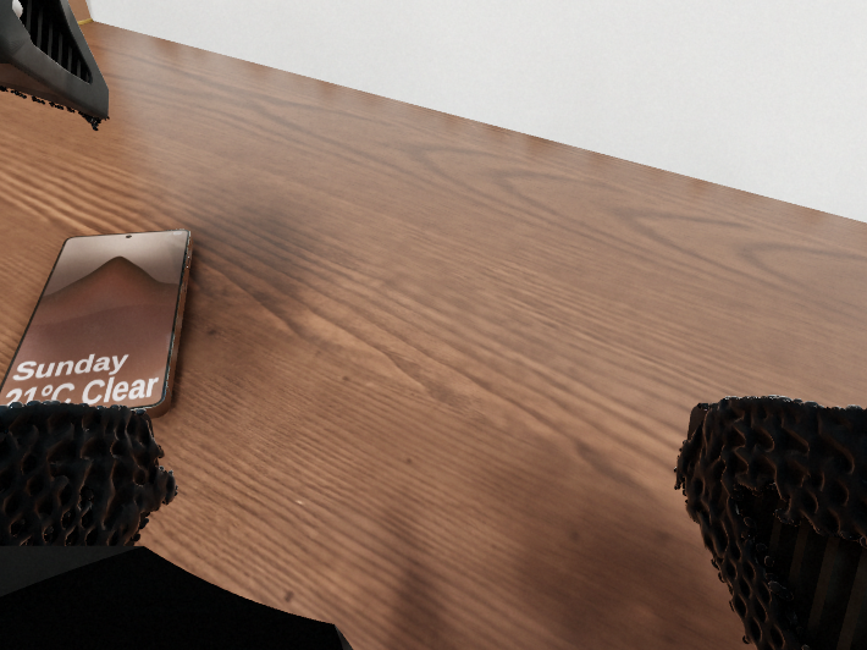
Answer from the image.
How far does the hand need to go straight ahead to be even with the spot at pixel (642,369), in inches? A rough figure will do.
Still 8 inches.

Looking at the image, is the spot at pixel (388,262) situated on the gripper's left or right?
My answer: left.

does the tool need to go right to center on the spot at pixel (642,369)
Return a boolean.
true

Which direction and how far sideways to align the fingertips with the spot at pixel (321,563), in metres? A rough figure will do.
About 0.05 metres left.

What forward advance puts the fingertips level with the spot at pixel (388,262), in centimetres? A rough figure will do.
29 centimetres more.

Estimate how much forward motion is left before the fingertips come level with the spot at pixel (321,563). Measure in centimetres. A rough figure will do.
Close to 10 centimetres.

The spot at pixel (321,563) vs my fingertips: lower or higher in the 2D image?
In the 2D image, the spot at pixel (321,563) appears lower than the fingertips.

